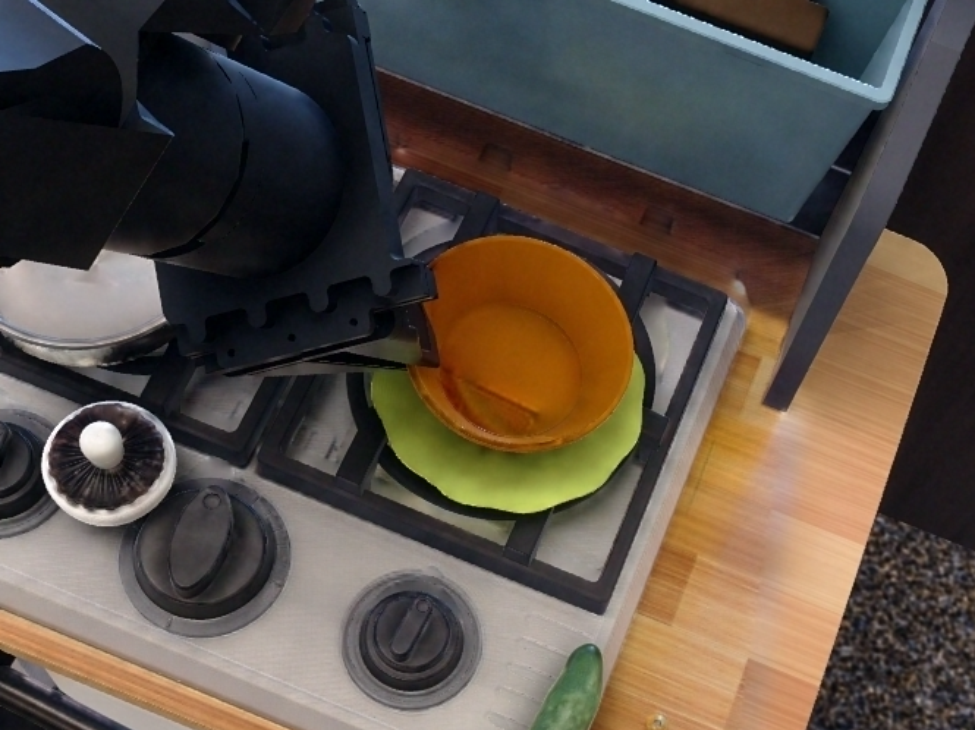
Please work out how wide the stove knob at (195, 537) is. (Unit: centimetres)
5 centimeters
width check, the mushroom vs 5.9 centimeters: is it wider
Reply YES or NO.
NO
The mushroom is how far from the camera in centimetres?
56 centimeters
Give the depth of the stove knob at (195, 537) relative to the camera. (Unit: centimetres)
56 centimeters
